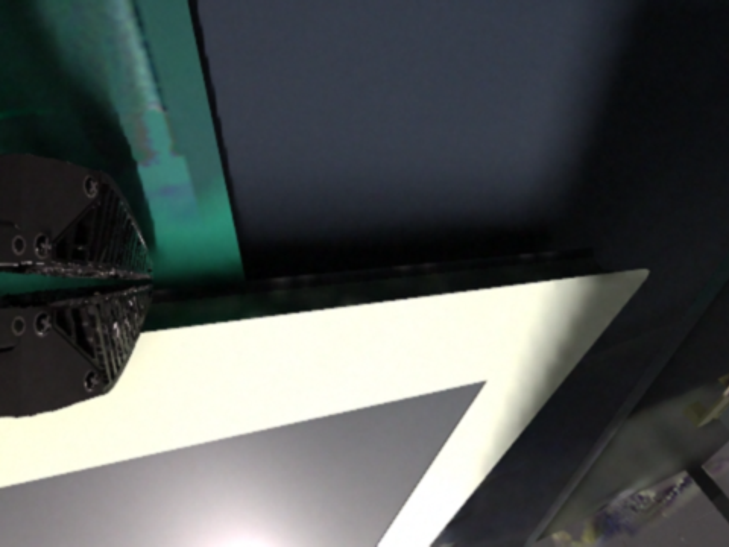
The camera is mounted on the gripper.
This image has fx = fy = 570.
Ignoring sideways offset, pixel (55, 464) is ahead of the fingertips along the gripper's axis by 19 millimeters.
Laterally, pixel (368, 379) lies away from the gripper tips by 74 millimeters to the right.
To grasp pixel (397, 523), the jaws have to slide right.
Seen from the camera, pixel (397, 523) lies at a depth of 449 millimeters.
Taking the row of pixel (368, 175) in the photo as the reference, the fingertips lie below it.
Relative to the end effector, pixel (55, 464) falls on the left.
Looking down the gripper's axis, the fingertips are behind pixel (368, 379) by 80 millimeters.
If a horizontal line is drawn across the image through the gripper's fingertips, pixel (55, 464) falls below it.
